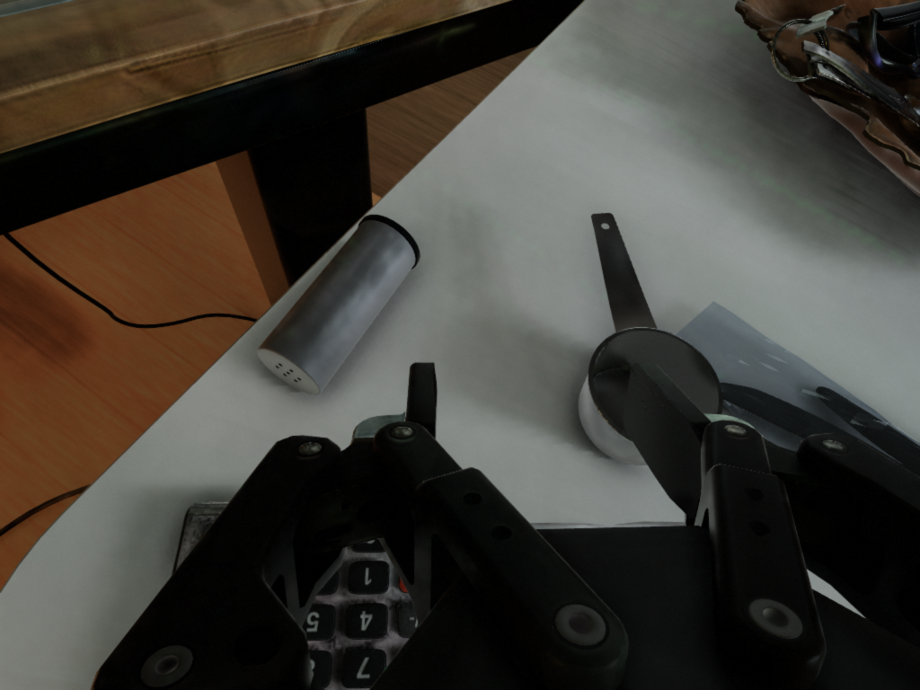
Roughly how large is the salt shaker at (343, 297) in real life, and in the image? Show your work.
Actual size ≈ 8.3 cm
Edge pixels: (282, 379), (395, 229)
Size in pixels = √((395 - 282)² + (379 - 229)²) = 188 px
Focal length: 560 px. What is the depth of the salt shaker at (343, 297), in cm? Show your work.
Distance from the camera = focal length · actual size / size in pixels = 560 · 8.3 / 188 = 24.7 cm
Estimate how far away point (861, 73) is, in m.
0.31
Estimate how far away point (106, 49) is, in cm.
31.9
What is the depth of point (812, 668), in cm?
6.6
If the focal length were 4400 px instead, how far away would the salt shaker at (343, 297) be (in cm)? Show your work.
Distance from the camera = focal length · actual size / size in pixels = 4400 · 8.3 / 188 = 194.3 cm
